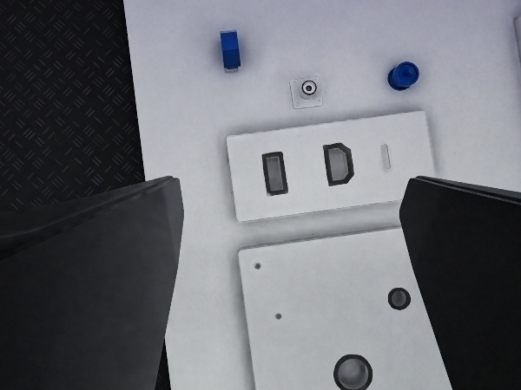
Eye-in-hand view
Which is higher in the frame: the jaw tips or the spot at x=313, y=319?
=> the jaw tips
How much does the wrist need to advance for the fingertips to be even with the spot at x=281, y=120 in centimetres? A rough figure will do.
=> 16
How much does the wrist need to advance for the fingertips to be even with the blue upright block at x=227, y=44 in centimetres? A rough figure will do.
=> 17
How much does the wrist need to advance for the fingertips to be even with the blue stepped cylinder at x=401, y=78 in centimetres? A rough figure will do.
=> 17
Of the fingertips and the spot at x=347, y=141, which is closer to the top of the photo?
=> the spot at x=347, y=141
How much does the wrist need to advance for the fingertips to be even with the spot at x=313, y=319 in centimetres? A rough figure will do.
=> 7
